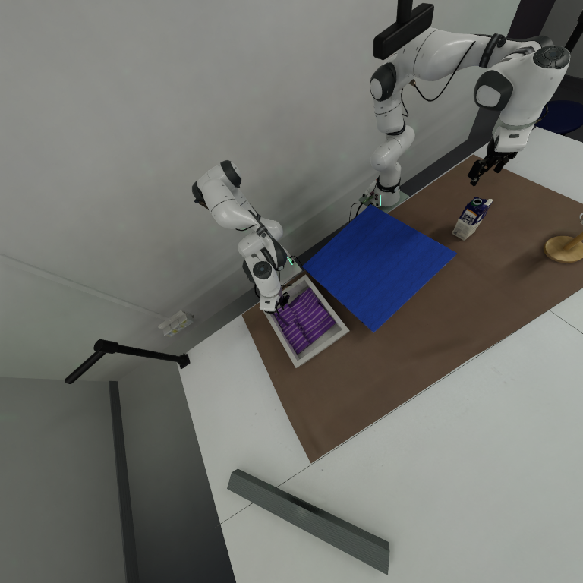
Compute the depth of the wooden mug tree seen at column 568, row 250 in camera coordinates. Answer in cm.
93.0 cm
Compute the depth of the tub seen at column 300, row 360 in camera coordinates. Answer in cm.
102.5 cm
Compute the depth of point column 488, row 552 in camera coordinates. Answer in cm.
69.9 cm
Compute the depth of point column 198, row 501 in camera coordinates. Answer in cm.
167.8 cm
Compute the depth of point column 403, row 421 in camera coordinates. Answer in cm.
88.9 cm
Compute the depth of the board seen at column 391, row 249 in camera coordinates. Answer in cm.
107.7 cm
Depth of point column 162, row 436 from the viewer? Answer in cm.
196.2 cm
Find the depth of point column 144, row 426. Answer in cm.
205.3 cm
